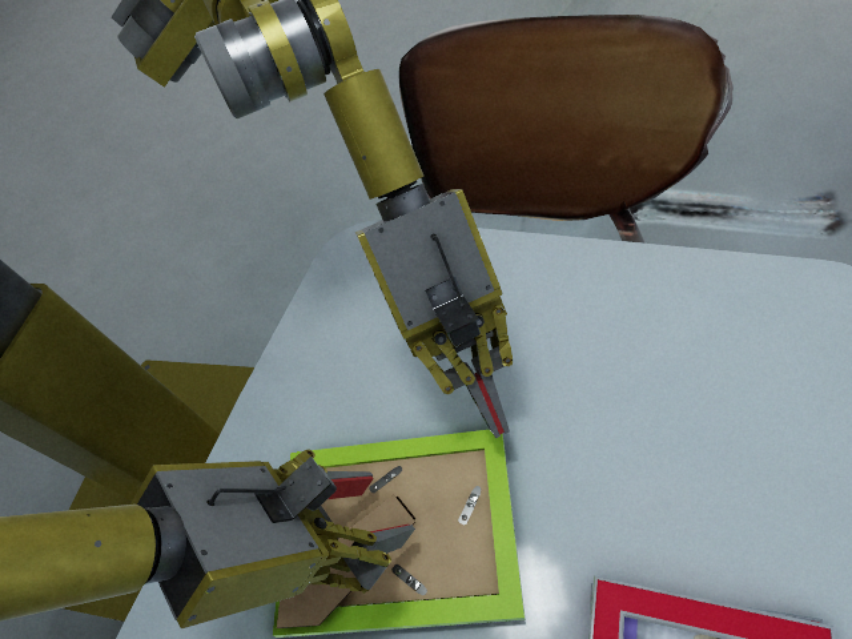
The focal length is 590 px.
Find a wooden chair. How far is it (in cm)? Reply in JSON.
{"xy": [493, 125], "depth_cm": 87.1}
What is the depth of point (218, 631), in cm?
53.9
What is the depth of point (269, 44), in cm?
40.8
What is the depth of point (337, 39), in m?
0.422
